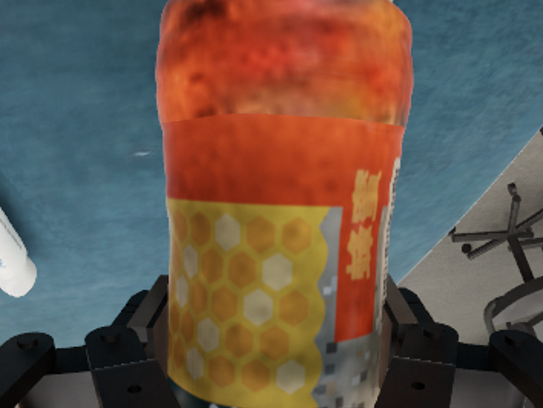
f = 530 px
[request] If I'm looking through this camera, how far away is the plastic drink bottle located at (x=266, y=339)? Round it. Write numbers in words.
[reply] eleven centimetres
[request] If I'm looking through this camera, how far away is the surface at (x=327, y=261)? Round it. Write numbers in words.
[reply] eleven centimetres
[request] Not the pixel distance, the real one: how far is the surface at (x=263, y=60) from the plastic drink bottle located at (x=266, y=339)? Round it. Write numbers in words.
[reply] six centimetres
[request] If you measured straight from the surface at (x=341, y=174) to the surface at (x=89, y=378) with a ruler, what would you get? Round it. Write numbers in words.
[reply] seven centimetres
